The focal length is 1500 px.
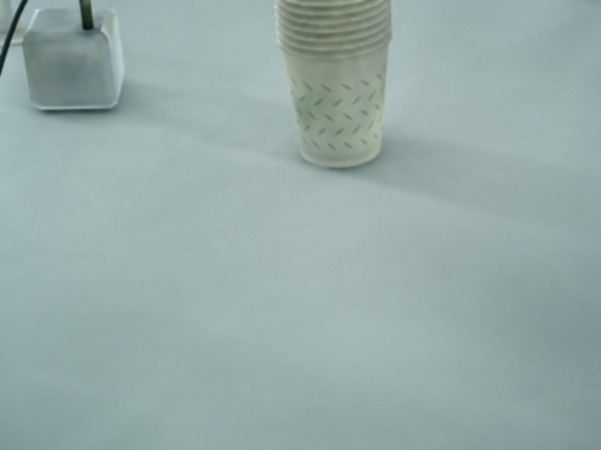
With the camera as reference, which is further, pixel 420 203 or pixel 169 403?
pixel 420 203

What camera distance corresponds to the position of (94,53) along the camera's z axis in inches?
42.55

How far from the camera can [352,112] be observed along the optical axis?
974 mm

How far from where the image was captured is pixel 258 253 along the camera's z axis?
0.904 metres

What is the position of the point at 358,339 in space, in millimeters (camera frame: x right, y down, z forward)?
(31, 62, 814)

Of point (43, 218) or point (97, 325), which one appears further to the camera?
point (43, 218)

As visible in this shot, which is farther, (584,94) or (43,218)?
(584,94)

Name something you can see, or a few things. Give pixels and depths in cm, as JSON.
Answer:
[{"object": "cream cup", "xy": [318, 33], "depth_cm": 94.3}, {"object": "pale grey cube", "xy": [72, 48], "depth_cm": 108.0}, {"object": "black cable", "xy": [2, 60], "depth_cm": 93.5}]

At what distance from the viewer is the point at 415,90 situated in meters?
1.101

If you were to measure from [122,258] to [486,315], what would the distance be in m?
0.228

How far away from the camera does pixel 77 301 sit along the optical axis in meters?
0.868

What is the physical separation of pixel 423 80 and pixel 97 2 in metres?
0.344

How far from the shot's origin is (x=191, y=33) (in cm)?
123.2

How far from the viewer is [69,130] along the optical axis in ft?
3.541

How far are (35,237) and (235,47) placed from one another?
32.0cm

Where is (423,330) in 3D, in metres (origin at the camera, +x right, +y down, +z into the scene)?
(0.067, 0.058, 0.818)

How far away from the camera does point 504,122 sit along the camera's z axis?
1.043 metres

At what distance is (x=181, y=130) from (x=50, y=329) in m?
0.263
